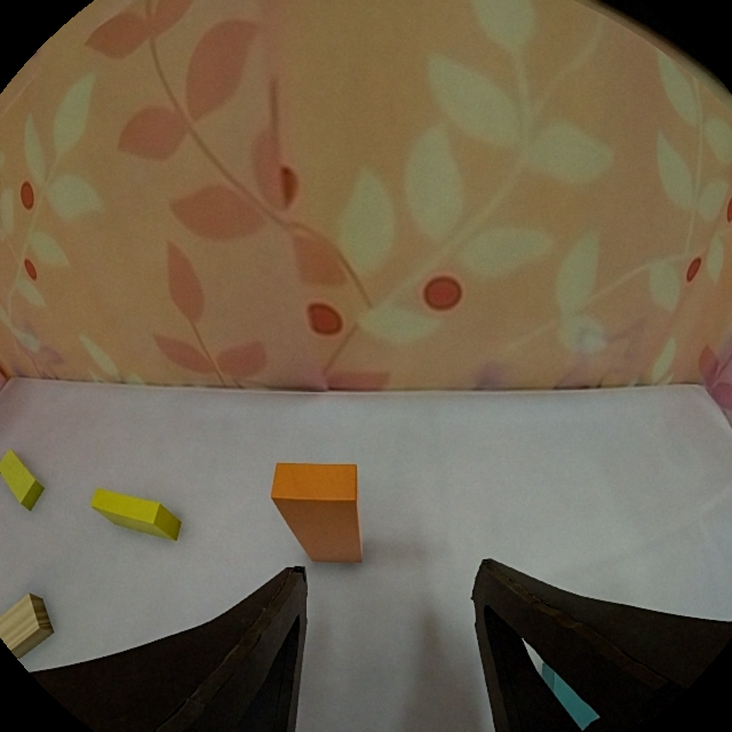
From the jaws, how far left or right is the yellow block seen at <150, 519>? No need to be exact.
left by 0.13 meters
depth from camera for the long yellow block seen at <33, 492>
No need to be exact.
about 0.14 meters
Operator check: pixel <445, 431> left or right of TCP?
right
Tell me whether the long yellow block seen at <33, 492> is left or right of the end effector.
left
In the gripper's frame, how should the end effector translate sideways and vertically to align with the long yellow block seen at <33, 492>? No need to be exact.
left by 0.30 meters, then down by 0.06 meters
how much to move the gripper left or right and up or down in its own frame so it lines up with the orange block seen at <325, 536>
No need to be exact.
left by 0.02 meters, then down by 0.02 meters
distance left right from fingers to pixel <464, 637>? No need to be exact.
right by 0.04 meters
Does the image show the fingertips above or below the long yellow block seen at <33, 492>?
below
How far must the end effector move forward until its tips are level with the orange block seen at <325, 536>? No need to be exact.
about 0.05 meters
